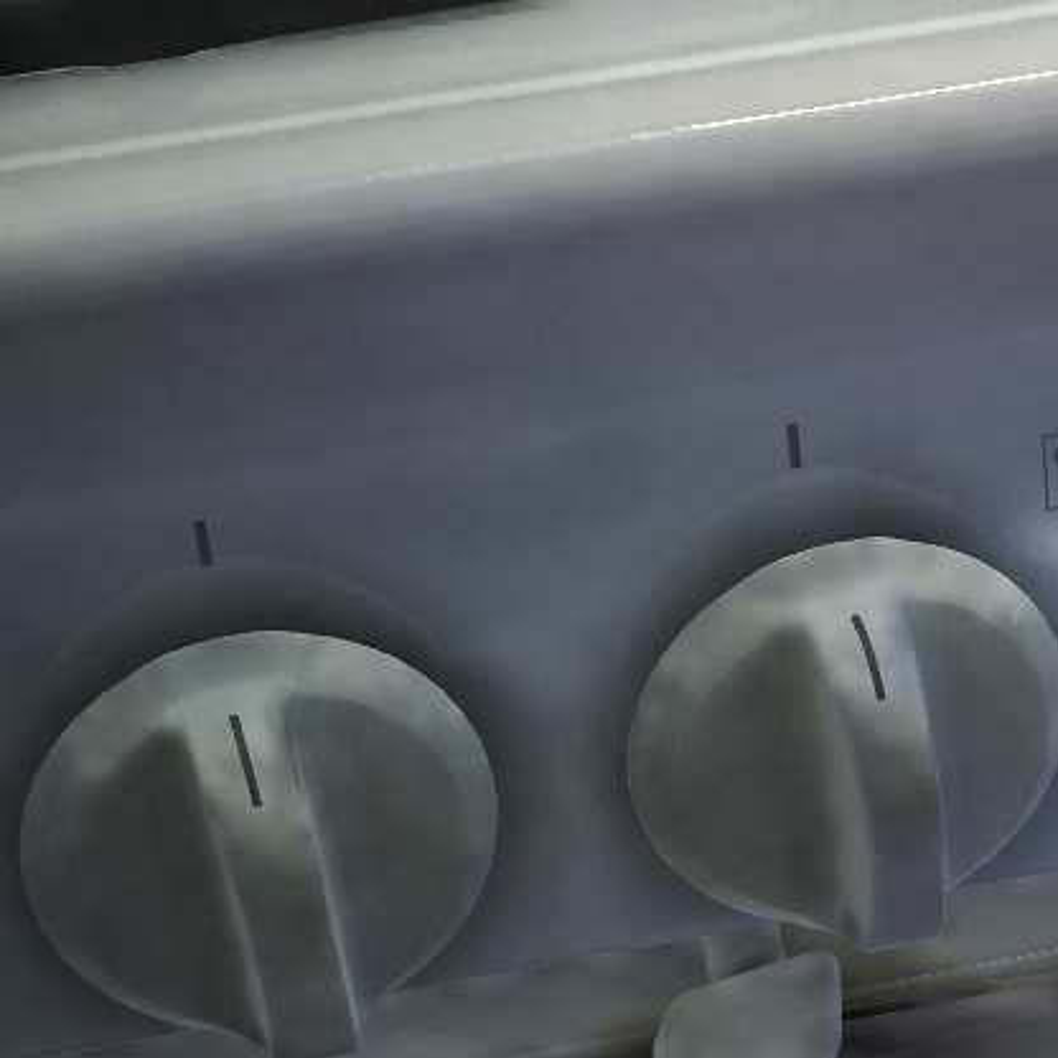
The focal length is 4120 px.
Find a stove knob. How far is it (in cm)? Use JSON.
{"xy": [265, 891], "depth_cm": 48.4}
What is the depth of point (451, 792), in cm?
50.3
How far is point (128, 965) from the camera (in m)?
0.50
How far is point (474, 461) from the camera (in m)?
0.50
